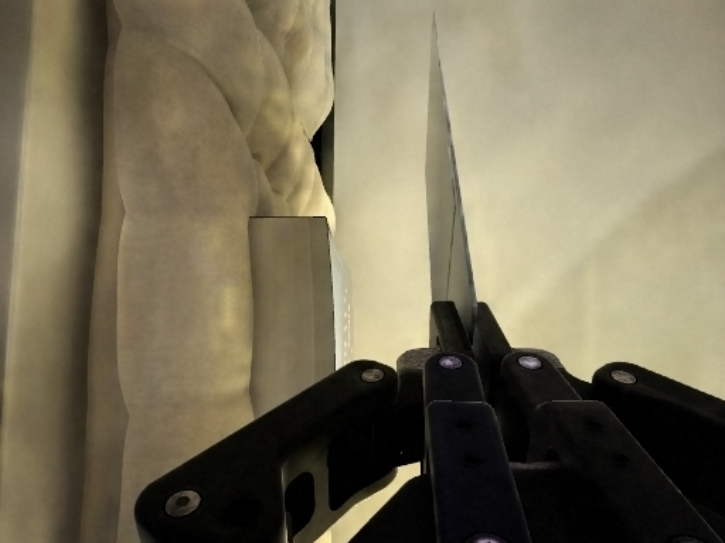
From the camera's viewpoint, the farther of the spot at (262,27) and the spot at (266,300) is the spot at (262,27).
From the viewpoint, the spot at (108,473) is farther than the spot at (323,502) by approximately 99 mm.
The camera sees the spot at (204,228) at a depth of 229 mm.
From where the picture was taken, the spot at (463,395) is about 110 mm away.
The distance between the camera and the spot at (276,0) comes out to 394 mm.
